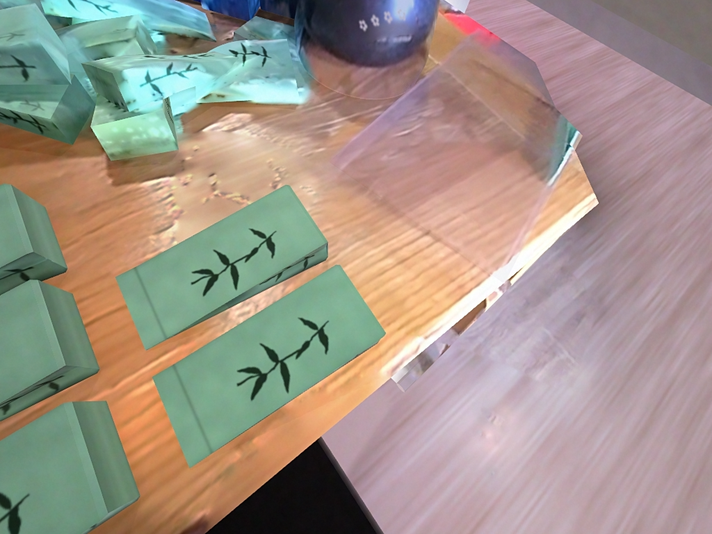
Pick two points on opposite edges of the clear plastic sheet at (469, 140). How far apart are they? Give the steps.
Physical span ≈ 18.9 cm
Edge pixels: (402, 94), (549, 196)
Span in pixels = √((549 − 402)² + (196 − 94)²) = 179 px
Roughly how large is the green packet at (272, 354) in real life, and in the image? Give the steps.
Physical span ≈ 13.3 cm
Edge pixels: (170, 422), (361, 296)
Span in pixels = √((361 − 170)² + (422 − 296)²) = 229 px
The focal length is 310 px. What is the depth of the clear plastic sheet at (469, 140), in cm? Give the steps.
Distance = focal length × physical span ÷ span in pixels = 310 × 18.9 ÷ 179 = 32.7 cm
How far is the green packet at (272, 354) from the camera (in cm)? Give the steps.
Distance = focal length × physical span ÷ span in pixels = 310 × 13.3 ÷ 229 = 18.0 cm
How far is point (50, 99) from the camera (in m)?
0.235
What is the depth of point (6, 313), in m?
0.168
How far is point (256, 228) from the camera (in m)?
0.221
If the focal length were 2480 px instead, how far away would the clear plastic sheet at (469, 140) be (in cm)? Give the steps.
Distance = focal length × physical span ÷ span in pixels = 2480 × 18.9 ÷ 179 = 261.9 cm
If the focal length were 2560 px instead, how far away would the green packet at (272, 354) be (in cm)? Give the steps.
Distance = focal length × physical span ÷ span in pixels = 2560 × 13.3 ÷ 229 = 148.7 cm
